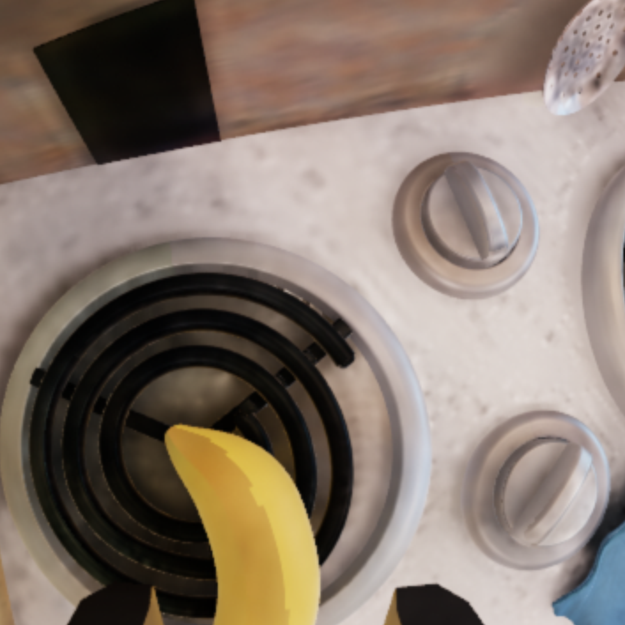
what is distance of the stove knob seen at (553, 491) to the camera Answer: 0.156 m
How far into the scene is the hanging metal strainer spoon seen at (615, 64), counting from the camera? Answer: 0.171 m
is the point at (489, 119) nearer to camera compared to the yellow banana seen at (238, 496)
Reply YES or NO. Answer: NO
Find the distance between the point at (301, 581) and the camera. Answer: 0.125 m
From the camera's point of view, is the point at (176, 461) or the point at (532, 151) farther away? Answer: the point at (532, 151)
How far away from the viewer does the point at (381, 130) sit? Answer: 0.199 m
